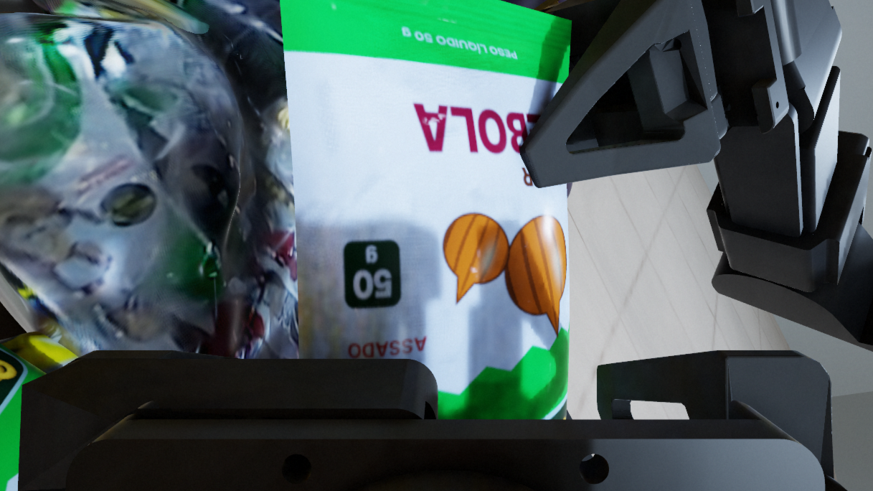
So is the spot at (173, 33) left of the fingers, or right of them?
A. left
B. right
A. left
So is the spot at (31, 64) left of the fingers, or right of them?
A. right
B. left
B. left
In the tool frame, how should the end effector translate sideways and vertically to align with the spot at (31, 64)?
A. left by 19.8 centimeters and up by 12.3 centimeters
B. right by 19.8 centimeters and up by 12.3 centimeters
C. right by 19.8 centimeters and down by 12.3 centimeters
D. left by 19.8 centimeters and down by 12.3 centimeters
A. left by 19.8 centimeters and up by 12.3 centimeters
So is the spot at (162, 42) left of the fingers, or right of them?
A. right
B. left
B. left
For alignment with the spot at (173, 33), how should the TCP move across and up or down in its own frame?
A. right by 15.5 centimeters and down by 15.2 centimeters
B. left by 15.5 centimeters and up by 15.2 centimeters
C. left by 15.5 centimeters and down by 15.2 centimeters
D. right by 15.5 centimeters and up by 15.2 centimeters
B. left by 15.5 centimeters and up by 15.2 centimeters
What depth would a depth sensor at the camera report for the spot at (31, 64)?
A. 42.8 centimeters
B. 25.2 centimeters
B. 25.2 centimeters
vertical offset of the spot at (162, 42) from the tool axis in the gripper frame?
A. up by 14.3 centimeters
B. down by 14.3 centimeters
A. up by 14.3 centimeters
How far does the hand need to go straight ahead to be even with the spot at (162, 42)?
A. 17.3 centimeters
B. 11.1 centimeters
B. 11.1 centimeters
